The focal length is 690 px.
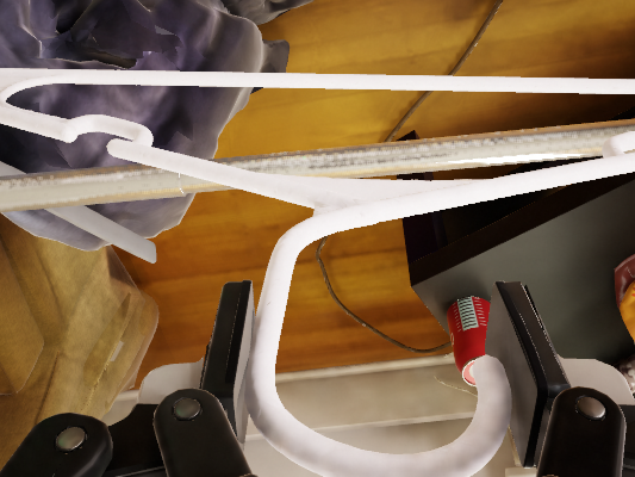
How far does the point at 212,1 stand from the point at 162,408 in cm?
74.3

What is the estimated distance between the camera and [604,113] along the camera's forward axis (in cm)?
127.3

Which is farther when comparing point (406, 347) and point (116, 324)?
point (406, 347)

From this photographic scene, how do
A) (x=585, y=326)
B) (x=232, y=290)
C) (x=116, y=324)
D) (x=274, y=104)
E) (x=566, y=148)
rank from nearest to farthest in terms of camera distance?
(x=232, y=290) → (x=566, y=148) → (x=585, y=326) → (x=274, y=104) → (x=116, y=324)

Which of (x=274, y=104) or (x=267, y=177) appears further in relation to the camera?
(x=274, y=104)

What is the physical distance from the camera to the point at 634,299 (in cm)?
91.6

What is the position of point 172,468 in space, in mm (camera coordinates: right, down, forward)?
(-23, 36, 109)

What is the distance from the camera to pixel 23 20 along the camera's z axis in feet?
1.78

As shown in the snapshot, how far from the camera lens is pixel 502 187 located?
0.23 m

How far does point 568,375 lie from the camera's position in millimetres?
133

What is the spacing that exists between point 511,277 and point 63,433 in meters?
0.89

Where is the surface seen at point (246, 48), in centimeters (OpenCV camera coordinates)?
(-8.4, -22.4, 81.7)

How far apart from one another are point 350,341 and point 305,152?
4.261 feet

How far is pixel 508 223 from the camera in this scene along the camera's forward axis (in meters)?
0.93

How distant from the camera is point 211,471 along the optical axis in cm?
10.8

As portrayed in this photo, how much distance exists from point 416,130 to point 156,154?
1097 mm

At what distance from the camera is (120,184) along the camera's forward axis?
377mm
